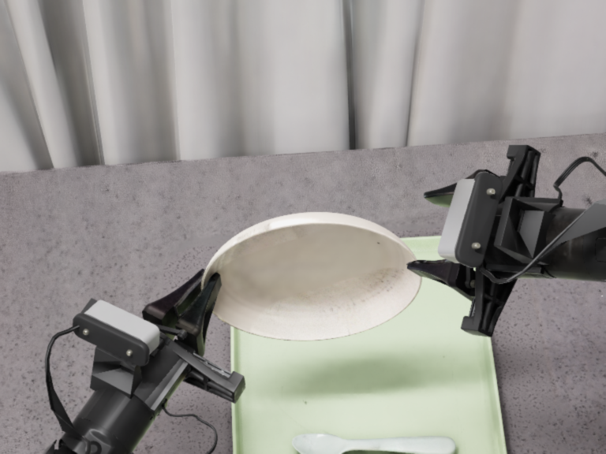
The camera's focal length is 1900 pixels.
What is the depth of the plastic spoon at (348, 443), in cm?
184.2
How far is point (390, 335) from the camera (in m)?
1.951
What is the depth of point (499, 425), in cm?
185.3
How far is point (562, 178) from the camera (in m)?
1.546
